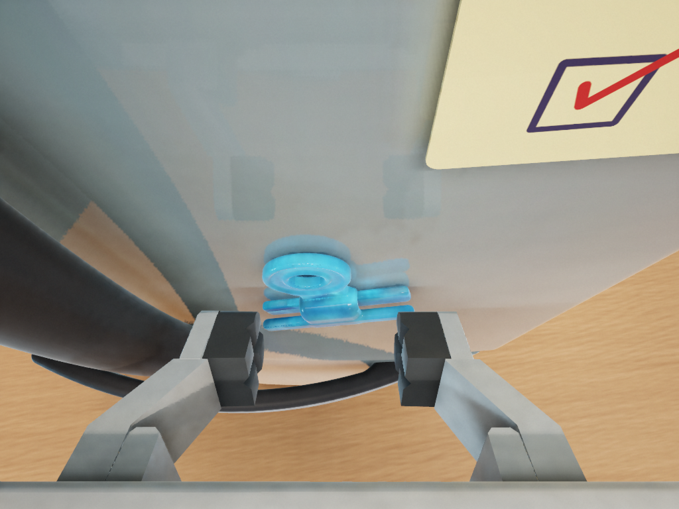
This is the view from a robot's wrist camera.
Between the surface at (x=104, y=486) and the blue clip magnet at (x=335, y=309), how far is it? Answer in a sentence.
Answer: My estimate is 74 mm.
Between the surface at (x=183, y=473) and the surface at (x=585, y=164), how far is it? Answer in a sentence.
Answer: My estimate is 461 mm.
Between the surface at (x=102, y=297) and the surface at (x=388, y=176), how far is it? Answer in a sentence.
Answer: My estimate is 61 mm.
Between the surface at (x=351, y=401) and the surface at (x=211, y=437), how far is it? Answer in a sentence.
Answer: My estimate is 151 mm.
